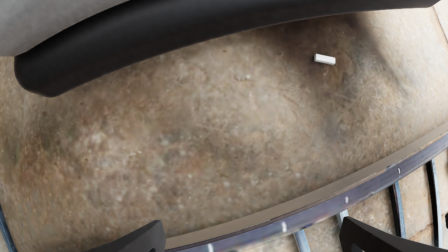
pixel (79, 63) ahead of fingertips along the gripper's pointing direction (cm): 6.0
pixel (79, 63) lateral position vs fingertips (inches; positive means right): -5.0
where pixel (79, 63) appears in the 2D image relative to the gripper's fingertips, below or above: above
